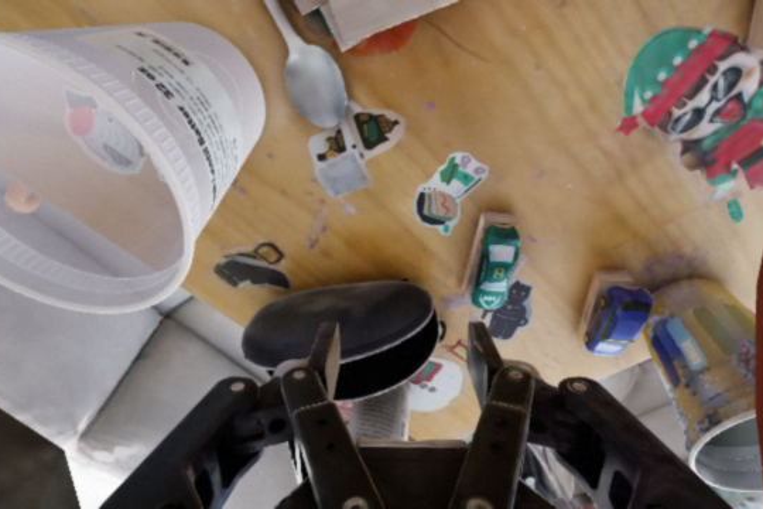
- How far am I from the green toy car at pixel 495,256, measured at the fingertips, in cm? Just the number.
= 12.5
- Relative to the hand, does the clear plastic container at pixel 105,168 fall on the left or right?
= left
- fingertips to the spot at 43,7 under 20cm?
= no
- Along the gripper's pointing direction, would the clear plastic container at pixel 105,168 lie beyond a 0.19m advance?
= no
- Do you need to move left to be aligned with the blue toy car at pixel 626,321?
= no
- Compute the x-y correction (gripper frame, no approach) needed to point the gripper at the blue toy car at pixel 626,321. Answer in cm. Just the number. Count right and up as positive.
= [17.0, -5.0]
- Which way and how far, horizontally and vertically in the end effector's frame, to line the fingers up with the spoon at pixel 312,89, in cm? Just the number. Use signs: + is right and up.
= [-5.3, 11.0]
